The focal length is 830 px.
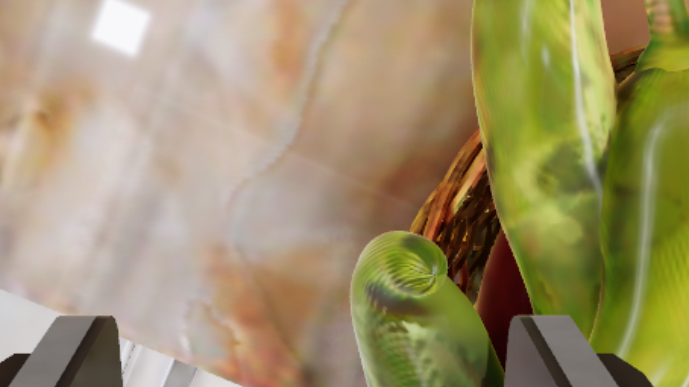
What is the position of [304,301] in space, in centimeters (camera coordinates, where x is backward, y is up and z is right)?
(-29.7, -3.9, -1.5)

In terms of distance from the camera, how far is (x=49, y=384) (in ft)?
0.289

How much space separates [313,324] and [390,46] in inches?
4.07

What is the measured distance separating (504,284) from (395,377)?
0.190ft

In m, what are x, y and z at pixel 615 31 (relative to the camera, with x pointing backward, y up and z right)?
(-0.272, 0.052, 0.088)

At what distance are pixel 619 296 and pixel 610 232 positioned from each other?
16 millimetres

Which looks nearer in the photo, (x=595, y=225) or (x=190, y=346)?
(x=595, y=225)

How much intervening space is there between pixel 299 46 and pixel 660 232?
12.8cm

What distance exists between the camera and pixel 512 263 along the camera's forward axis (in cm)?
25.6

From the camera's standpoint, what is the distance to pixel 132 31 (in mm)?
266

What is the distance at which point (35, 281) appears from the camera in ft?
0.955

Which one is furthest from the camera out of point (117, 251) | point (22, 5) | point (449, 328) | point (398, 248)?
point (117, 251)

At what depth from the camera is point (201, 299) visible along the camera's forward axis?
296 mm

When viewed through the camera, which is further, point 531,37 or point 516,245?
point 516,245

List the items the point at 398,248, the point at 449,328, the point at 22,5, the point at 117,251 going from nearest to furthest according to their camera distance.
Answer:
1. the point at 398,248
2. the point at 449,328
3. the point at 22,5
4. the point at 117,251

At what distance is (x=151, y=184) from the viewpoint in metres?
0.282

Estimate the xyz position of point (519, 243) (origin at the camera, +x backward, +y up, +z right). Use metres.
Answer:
(-0.227, -0.014, 0.048)

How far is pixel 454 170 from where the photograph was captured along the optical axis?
247mm

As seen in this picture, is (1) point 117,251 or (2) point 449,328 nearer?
(2) point 449,328

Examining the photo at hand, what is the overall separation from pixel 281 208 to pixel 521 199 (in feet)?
0.315

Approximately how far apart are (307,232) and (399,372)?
8.5cm

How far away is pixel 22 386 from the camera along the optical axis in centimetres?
8.8

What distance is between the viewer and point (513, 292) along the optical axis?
0.255m
